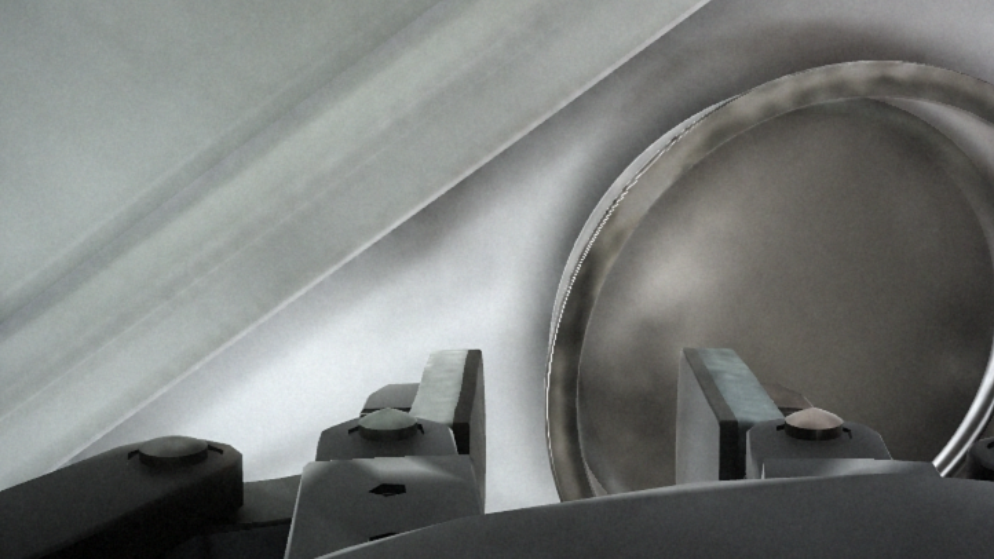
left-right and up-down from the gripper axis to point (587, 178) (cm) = right by 0.3 / up by 2.8
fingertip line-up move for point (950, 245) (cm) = right by 6.7 / up by 1.5
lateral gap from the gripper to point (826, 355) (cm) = right by 4.5
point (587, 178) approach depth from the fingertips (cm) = 4.5
